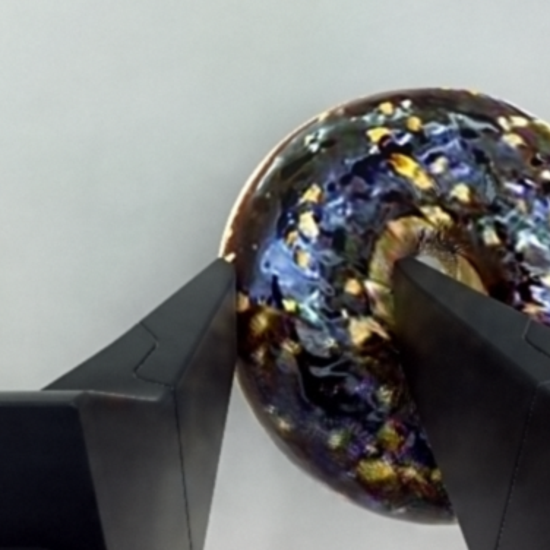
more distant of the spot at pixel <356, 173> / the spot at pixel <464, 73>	spot at pixel <464, 73>
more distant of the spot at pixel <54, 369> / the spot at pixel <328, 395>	spot at pixel <54, 369>
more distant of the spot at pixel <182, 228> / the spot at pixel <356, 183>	spot at pixel <182, 228>
